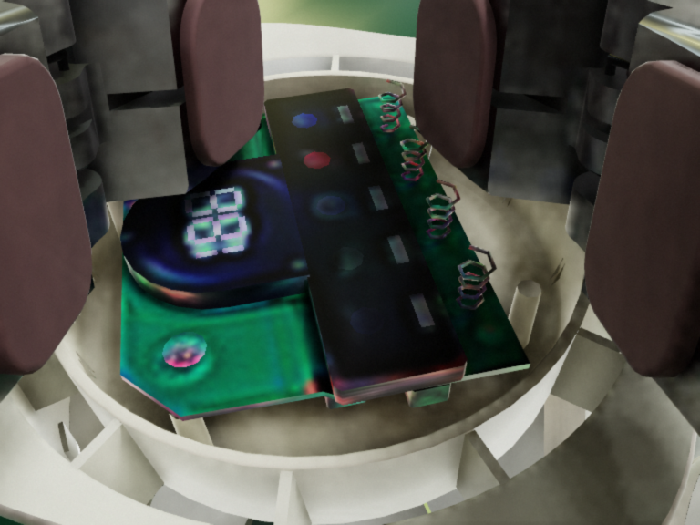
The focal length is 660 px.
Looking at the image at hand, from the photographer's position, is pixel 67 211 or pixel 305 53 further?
pixel 305 53

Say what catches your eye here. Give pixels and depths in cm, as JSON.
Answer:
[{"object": "circuit board", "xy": [235, 314], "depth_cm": 11.9}]

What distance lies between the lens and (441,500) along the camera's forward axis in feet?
0.561

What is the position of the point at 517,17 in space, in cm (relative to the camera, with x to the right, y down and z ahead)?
(2.5, -3.7, 10.0)

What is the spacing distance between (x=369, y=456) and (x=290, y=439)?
29mm

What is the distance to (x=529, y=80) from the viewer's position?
0.339ft

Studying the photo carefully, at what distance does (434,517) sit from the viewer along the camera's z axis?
91 millimetres

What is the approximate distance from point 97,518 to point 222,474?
19 mm

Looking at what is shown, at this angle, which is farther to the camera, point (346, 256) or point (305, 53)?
point (305, 53)

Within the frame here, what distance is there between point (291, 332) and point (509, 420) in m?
0.039

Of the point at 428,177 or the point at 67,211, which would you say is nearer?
the point at 67,211

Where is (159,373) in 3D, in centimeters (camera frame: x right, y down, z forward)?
(-3.2, 1.8, 11.0)

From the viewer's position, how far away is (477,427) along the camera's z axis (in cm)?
10.0

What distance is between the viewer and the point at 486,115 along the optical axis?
0.109 m

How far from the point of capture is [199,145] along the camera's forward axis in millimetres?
111

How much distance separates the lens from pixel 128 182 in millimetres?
109

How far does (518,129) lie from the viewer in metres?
0.107

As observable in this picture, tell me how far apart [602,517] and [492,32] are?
7.2cm
